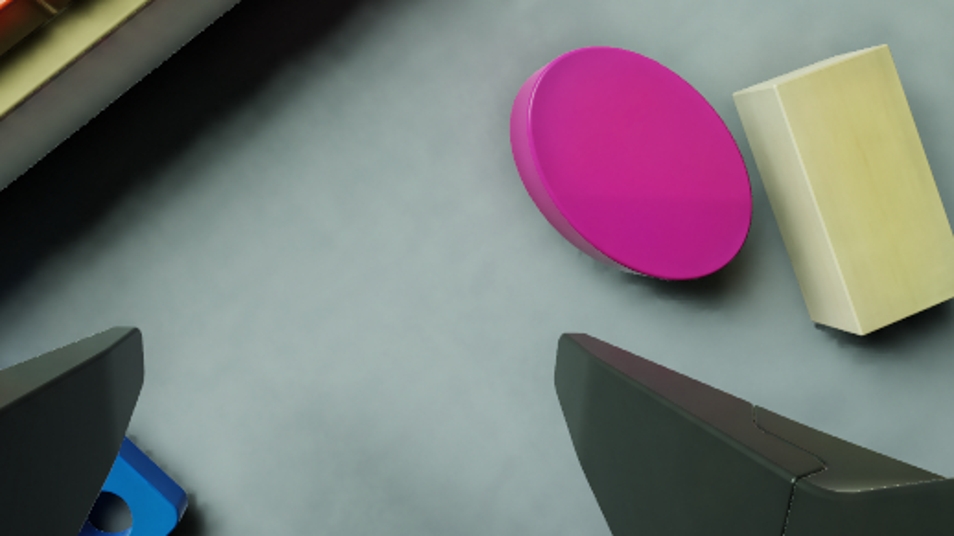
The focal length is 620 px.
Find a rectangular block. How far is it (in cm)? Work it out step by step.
Location: (838, 164)
Edges: (808, 66), (898, 320)
Size in the image = sqrt((898 - 808)^2 + (320 - 66)^2) = 269 px
True size: about 6.0 cm
Distance from the camera = focal length * true size / size in the image = 620 * 6.0 / 269 = 13.8 cm
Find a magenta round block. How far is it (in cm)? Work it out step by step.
Location: (614, 115)
Edges: (537, 71), (730, 263)
Size in the image = sqrt((730 - 537)^2 + (263 - 71)^2) = 272 px
True size: about 5.9 cm
Distance from the camera = focal length * true size / size in the image = 620 * 5.9 / 272 = 13.4 cm
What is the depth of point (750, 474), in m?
0.062
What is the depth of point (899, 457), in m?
0.154
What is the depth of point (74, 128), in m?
0.133
